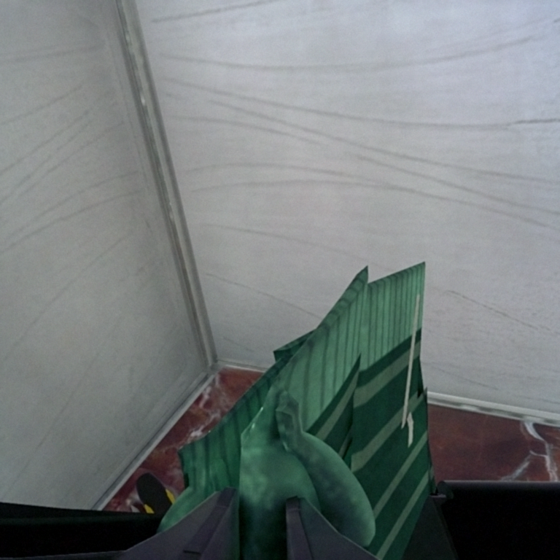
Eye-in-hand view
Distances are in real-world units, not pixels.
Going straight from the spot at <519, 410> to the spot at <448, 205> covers 257 mm.
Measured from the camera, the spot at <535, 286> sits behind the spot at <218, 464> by 378 mm.
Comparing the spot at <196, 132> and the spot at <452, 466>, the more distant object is the spot at <196, 132>.
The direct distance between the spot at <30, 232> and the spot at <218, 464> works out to 426 mm.
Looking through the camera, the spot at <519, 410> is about 584 mm away.
